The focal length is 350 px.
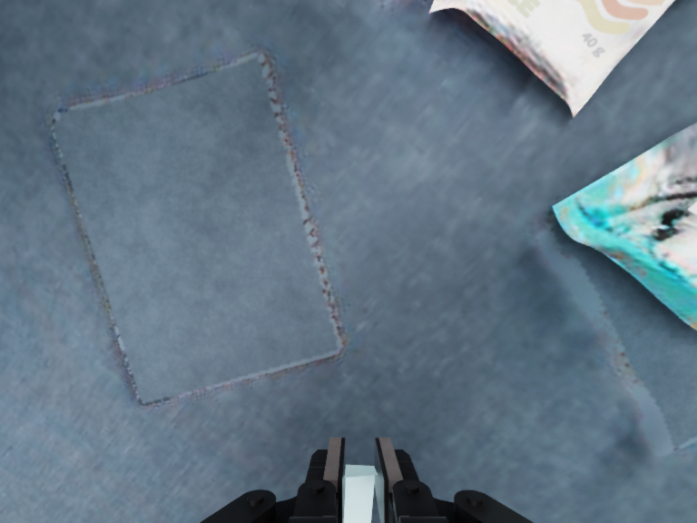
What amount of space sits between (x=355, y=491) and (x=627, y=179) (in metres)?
0.238

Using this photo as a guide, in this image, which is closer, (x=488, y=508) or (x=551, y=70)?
(x=488, y=508)

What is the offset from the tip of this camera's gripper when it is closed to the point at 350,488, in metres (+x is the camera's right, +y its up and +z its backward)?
(-0.004, -0.021, -0.019)

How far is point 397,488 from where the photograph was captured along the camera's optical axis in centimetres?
11.1

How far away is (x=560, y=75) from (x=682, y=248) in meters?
0.129

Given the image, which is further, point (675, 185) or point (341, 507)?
point (675, 185)

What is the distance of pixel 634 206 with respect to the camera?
21.2 cm

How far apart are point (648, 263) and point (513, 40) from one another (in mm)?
164

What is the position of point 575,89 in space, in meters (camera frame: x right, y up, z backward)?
(0.144, 0.109, -0.220)

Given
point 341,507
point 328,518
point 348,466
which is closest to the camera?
point 328,518

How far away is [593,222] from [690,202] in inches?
1.88

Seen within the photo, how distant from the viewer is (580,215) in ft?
0.734

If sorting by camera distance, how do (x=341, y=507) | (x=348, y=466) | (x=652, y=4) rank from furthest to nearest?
(x=652, y=4)
(x=348, y=466)
(x=341, y=507)

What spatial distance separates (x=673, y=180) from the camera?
8.09 inches

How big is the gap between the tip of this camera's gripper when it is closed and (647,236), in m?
0.217

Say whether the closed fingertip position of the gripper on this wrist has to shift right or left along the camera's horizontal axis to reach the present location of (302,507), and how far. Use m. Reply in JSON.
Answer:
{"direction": "left", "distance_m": 0.018}

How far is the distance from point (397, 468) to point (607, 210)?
7.95 inches

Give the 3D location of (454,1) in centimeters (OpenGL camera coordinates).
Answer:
(6.6, 16.2, -21.7)

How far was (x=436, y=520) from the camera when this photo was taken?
0.089 meters

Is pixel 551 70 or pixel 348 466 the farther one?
pixel 551 70

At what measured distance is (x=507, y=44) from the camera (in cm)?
21.8

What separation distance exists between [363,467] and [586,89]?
0.254 meters

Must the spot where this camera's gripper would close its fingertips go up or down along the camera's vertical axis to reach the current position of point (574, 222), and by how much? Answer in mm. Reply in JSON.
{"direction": "up", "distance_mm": 112}

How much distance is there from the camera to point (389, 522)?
0.115 meters

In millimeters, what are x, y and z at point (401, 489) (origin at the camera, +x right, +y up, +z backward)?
(17, -73, -111)

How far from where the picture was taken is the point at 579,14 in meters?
0.203

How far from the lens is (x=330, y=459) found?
0.132 metres
